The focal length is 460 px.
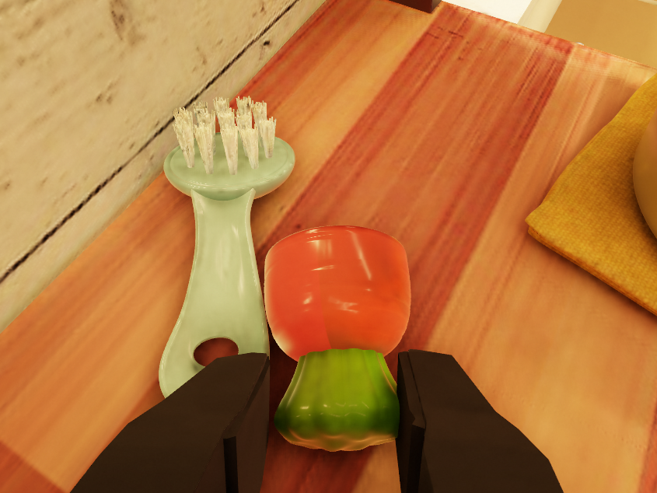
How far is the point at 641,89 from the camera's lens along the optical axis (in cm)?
16.3

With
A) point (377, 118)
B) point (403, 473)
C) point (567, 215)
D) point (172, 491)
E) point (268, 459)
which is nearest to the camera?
point (172, 491)

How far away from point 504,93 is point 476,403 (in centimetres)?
13.8

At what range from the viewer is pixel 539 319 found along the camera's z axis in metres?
0.13

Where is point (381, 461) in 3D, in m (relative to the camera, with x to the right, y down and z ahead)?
(0.013, 0.053, 0.114)

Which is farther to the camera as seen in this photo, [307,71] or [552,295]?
[307,71]

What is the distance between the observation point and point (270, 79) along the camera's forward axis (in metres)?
0.19

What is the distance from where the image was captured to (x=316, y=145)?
0.17 m

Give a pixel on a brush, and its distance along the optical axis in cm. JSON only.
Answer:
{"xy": [250, 169], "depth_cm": 14.1}

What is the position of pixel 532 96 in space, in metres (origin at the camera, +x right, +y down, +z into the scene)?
(0.079, -0.059, 0.178)

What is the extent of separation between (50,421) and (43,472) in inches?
0.48

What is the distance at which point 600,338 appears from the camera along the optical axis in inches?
5.03

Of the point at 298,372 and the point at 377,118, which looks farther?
the point at 377,118

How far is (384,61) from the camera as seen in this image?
19.1 cm

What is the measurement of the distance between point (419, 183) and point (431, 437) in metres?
0.10

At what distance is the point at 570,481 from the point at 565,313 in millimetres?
44

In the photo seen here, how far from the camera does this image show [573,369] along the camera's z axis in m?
0.12

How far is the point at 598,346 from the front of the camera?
12.7 centimetres
